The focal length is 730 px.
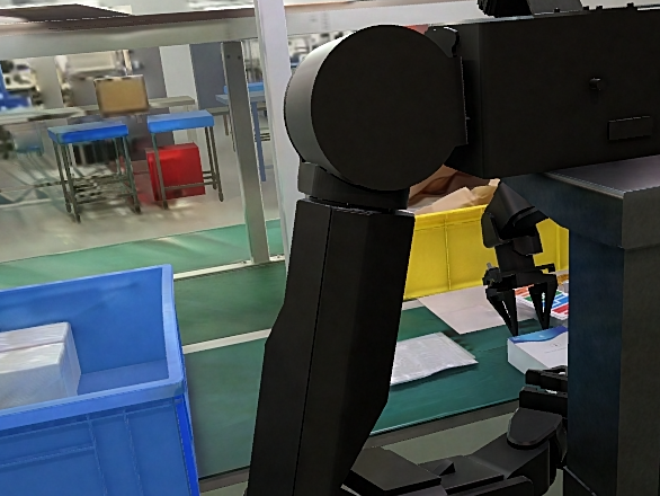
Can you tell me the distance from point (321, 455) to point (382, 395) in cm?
6.9

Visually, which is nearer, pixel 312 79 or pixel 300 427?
pixel 312 79

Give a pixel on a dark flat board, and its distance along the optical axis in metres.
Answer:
(0,14), 1.148 metres

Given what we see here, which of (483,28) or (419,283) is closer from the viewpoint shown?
(483,28)

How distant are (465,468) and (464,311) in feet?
1.966

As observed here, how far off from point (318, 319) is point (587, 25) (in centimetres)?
30.4

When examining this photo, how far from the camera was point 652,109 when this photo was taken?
0.584 meters

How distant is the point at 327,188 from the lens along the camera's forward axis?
562 millimetres

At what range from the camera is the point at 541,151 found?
0.566 m

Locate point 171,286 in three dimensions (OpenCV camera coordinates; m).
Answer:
(-0.238, 0.059, 1.120)

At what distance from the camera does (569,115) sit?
56.5cm

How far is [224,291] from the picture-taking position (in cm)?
160.2

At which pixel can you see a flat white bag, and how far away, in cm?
(443, 354), 113.8 cm

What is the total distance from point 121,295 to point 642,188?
92.7 centimetres

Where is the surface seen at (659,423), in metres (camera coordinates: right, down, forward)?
(0.259, 0.138, 0.554)

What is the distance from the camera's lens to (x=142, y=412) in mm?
813

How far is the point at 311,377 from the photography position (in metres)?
0.564

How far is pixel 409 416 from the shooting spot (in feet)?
3.271

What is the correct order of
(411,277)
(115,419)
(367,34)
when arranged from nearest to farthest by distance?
1. (367,34)
2. (115,419)
3. (411,277)
